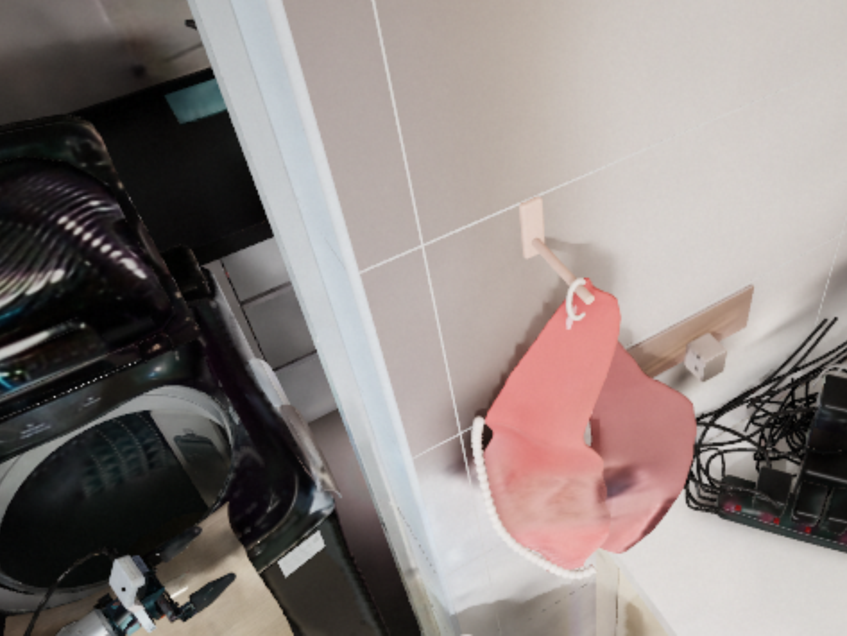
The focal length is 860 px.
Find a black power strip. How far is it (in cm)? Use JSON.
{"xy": [742, 506], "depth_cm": 128.5}
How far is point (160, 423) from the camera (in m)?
1.728
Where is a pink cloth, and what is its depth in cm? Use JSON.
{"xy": [595, 382], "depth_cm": 88.9}
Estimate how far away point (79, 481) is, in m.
1.715
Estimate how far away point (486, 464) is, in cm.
102.4
